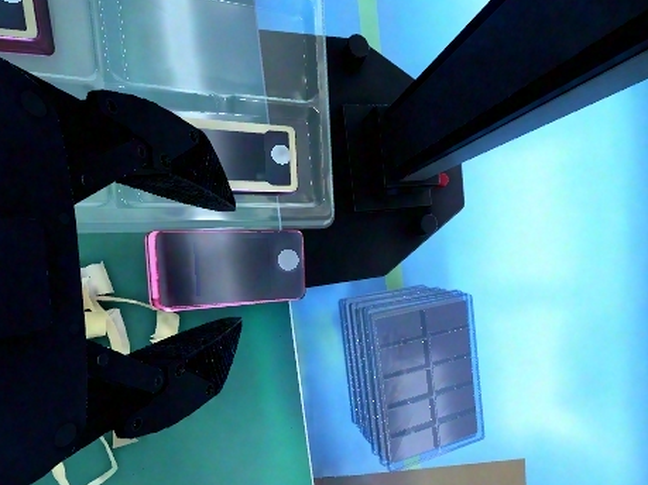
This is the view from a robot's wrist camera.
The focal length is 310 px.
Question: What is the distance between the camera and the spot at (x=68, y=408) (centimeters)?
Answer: About 6.7 centimeters

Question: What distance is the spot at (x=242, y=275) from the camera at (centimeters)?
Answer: About 22.6 centimeters

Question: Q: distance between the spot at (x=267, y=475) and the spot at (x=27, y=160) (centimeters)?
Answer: About 29.8 centimeters

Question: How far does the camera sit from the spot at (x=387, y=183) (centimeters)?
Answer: About 69.4 centimeters

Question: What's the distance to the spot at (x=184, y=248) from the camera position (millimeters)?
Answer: About 220 millimeters

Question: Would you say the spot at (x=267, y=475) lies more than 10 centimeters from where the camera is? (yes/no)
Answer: Yes

